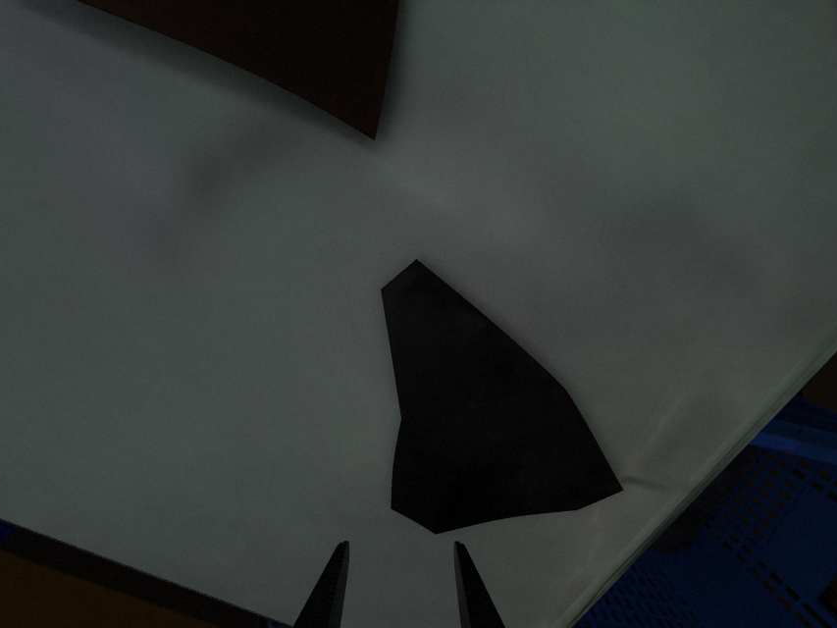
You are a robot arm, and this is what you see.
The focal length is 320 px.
the spot at pixel column 558, row 498 forward separation from the fingertips along the gripper's pointing direction ... 5 cm.
finger alignment to the spot at pixel column 472, row 319 ... Right by 2 cm, then up by 4 cm.
gripper translation to the spot at pixel column 419, row 343 ... Right by 1 cm, then up by 4 cm, then forward by 5 cm.
